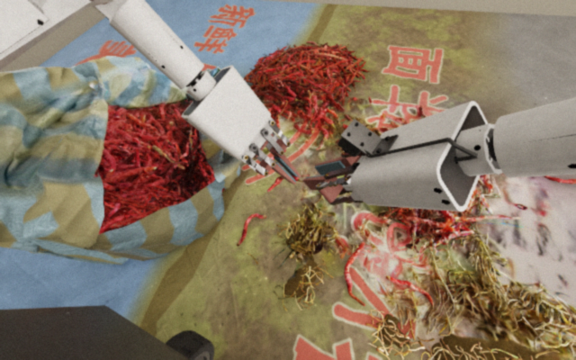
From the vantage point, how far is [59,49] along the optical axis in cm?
110.5

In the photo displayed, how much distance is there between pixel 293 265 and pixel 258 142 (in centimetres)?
28.7

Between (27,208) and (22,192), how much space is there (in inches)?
1.41

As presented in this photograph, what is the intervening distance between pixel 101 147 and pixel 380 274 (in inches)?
24.87

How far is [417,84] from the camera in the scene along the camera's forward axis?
676mm

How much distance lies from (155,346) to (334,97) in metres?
0.699

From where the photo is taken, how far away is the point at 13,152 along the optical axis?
363 millimetres

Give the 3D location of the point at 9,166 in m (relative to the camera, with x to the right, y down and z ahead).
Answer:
(-0.485, -0.023, 0.370)

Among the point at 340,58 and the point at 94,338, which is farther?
the point at 340,58

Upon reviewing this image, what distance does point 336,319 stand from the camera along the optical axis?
1.339 feet

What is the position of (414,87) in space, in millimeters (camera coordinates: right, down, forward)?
(399, -291, 670)

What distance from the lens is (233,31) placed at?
97.2 centimetres

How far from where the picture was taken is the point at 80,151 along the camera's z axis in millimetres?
412

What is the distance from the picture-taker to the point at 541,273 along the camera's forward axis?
0.405m

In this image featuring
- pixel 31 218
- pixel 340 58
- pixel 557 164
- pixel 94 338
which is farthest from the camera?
pixel 340 58

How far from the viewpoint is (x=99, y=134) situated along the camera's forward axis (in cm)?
43.9

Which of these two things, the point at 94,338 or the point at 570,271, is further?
the point at 570,271

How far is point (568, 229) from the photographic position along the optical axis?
1.429 ft

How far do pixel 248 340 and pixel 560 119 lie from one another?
500 millimetres

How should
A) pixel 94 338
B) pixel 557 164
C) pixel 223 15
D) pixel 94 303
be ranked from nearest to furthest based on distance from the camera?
pixel 557 164 < pixel 94 338 < pixel 94 303 < pixel 223 15

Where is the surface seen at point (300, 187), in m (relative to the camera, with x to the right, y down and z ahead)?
(0.032, 0.020, 0.554)

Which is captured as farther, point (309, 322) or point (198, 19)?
point (198, 19)

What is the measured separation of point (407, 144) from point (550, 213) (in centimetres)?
54.5
